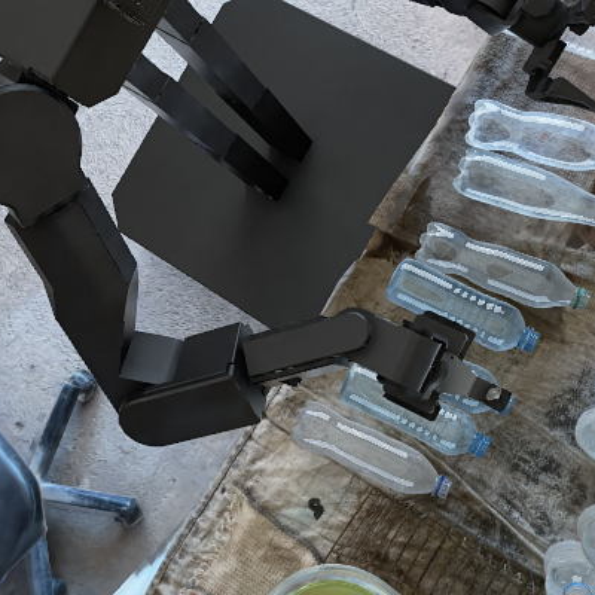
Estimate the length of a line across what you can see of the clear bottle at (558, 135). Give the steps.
Physical span ≈ 6.5 cm
Opposite edges: (551, 166), (563, 116)
Span in pixels = √((563 − 551)² + (166 − 116)²) = 51 px
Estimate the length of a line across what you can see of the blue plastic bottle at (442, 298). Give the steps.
Physical span ≈ 19.9 cm
Opposite edges: (392, 275), (535, 343)
Span in pixels = √((535 − 392)² + (343 − 275)²) = 158 px
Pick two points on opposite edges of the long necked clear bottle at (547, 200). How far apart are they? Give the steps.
Physical span ≈ 5.7 cm
Opposite edges: (542, 218), (556, 175)
Span in pixels = √((556 − 542)² + (218 − 175)²) = 45 px
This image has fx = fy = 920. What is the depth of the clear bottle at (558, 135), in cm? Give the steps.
Depth = focal length × physical span ÷ span in pixels = 920 × 6.5 ÷ 51 = 117.3 cm
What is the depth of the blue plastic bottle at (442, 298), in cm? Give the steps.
Depth = focal length × physical span ÷ span in pixels = 920 × 19.9 ÷ 158 = 115.9 cm
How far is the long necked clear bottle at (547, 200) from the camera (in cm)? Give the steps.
Depth = focal length × physical span ÷ span in pixels = 920 × 5.7 ÷ 45 = 116.5 cm
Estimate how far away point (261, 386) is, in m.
1.077
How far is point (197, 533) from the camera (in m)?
1.316
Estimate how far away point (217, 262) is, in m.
1.931
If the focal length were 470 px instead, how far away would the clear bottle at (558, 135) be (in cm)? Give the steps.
Depth = focal length × physical span ÷ span in pixels = 470 × 6.5 ÷ 51 = 59.9 cm
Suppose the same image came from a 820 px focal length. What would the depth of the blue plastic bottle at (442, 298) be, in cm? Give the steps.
Depth = focal length × physical span ÷ span in pixels = 820 × 19.9 ÷ 158 = 103.3 cm
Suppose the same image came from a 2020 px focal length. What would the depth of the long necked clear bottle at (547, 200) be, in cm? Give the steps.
Depth = focal length × physical span ÷ span in pixels = 2020 × 5.7 ÷ 45 = 255.9 cm
